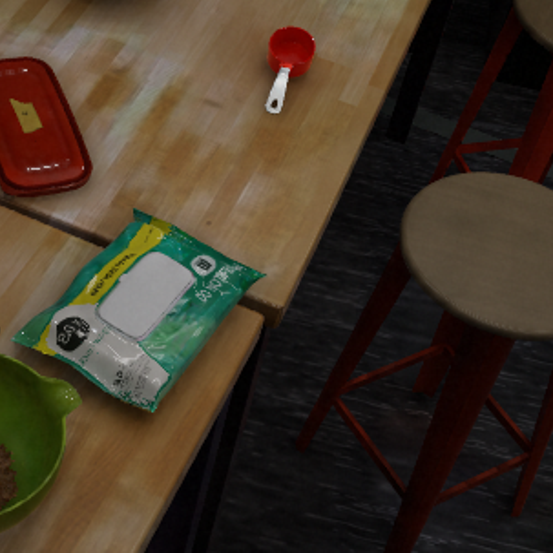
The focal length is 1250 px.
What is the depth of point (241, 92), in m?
1.63
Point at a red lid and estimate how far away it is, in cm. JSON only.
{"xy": [31, 139], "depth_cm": 150.8}
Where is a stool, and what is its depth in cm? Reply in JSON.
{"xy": [486, 285], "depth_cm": 186.2}
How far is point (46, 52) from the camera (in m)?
1.65
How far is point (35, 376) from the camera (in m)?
1.18
